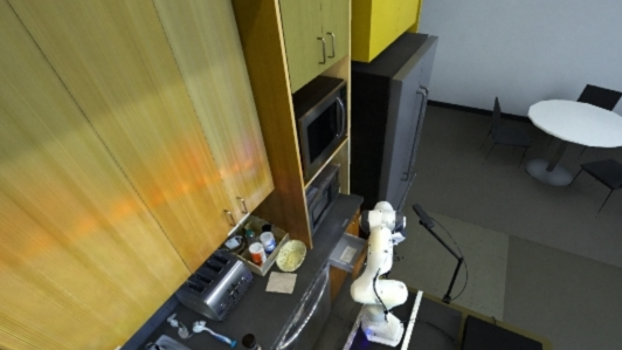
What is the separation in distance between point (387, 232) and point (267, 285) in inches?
33.27

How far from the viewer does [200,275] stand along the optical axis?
5.162 feet

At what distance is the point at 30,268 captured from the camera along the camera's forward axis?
76.8 centimetres

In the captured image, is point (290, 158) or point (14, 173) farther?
point (290, 158)

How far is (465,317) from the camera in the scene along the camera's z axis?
1.42 meters

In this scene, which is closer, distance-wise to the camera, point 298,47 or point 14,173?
point 14,173

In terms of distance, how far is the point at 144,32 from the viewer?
2.893ft

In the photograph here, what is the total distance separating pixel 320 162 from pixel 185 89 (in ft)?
2.60

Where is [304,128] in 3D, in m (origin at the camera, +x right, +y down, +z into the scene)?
(-0.015, -0.204, 1.378)

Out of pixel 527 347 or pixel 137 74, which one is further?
pixel 527 347

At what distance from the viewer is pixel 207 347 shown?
1.43 metres

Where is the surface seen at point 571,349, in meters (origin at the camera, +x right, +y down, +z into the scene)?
(1.999, 1.336, 1.875)

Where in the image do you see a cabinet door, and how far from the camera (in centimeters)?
[199, 21], 102.0 centimeters

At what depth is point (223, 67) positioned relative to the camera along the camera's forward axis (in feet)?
3.76

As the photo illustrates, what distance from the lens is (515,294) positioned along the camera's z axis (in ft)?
7.42

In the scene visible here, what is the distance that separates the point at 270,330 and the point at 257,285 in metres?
0.29

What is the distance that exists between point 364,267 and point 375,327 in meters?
1.33

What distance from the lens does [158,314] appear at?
1.54 m
